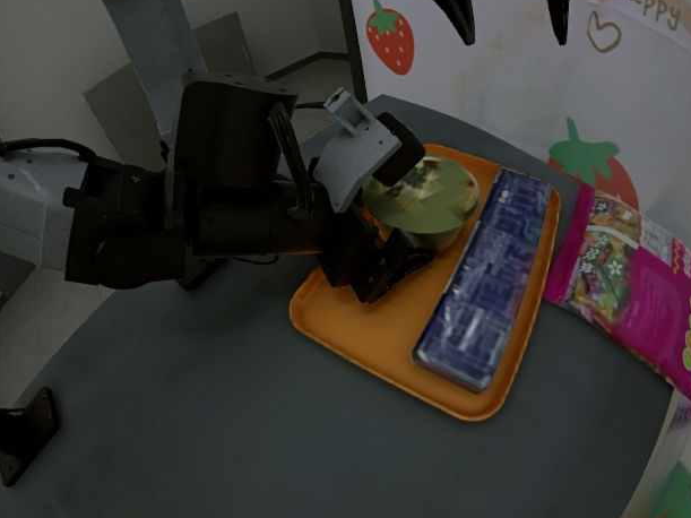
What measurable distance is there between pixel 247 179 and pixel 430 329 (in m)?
0.18

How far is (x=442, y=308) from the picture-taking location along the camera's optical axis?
0.831ft

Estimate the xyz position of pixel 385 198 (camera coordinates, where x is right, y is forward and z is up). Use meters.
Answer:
(0.036, 0.279, 0.055)

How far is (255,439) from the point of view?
23.6 cm

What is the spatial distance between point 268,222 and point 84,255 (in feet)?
0.40

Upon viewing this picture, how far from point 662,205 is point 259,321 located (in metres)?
0.58

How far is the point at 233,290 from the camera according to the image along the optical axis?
33.6 centimetres

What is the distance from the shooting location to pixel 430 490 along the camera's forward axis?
0.632 feet

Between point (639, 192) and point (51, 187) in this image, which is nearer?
point (51, 187)

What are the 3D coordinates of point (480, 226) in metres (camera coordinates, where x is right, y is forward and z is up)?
(0.136, 0.298, 0.032)

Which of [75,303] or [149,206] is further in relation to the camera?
[75,303]

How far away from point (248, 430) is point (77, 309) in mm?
1839

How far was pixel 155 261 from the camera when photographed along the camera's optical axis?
6.30 inches

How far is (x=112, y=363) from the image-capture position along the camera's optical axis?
0.30 meters

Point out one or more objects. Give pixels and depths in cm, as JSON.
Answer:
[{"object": "blue snack box", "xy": [472, 352], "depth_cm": 22.6}, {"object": "pink candy bag", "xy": [606, 250], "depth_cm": 25.3}]

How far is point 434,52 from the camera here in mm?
463

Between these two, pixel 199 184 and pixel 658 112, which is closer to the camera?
pixel 199 184

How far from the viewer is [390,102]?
0.54 m
